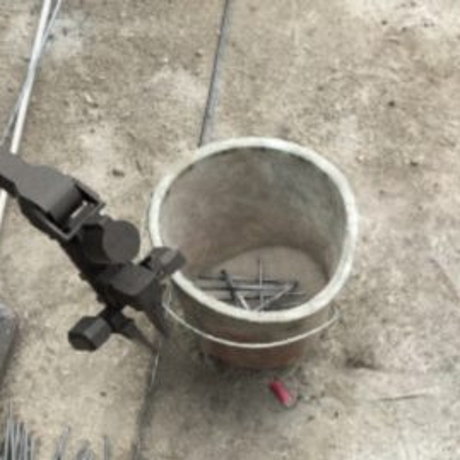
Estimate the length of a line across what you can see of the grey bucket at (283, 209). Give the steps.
Real size ≈ 32.7 cm
Edges: (214, 355), (277, 138)
Size in pixels = √((277 - 214)² + (355 - 138)²) = 226 px
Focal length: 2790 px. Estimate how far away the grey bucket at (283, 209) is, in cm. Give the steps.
Depth = focal length · real size / size in pixels = 2790 · 32.7 / 226 = 403.7 cm
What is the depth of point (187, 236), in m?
4.04
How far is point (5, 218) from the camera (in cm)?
415.8
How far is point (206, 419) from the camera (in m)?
4.04
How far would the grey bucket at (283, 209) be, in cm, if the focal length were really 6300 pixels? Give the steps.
Depth = focal length · real size / size in pixels = 6300 · 32.7 / 226 = 911.5 cm
